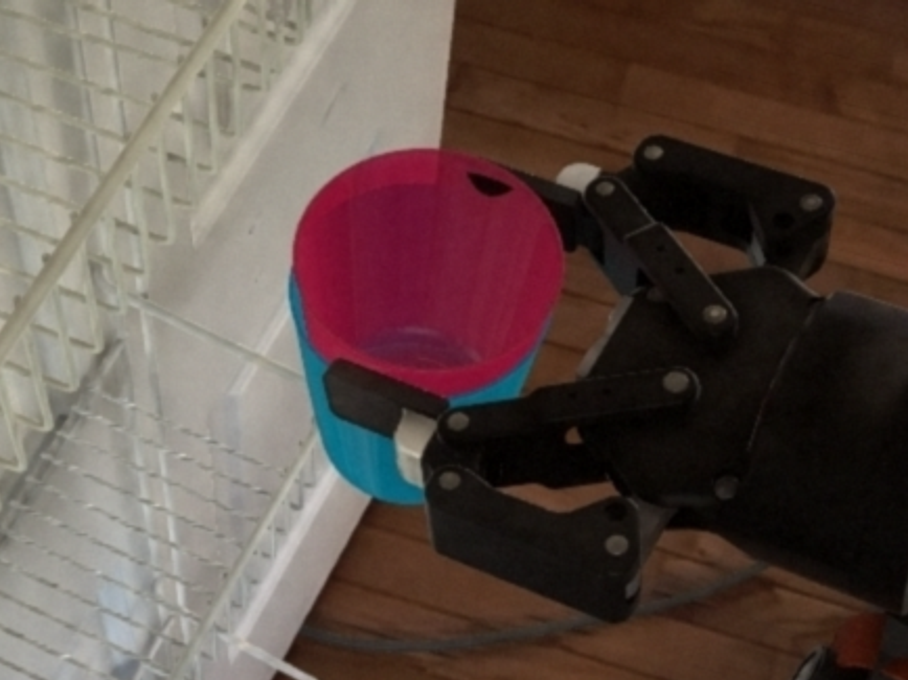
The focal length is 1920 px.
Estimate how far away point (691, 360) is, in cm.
51.7
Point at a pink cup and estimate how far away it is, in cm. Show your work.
Pixel: (400, 302)
Opposite edges: (297, 229), (554, 304)
Size in the image = √((554 − 297)² + (304 − 229)²) = 268 px
Real size ≈ 7.8 cm
Depth = focal length × real size / size in the image = 1920 × 7.8 / 268 = 55.9 cm
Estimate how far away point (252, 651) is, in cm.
108.1
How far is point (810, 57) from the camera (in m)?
1.919
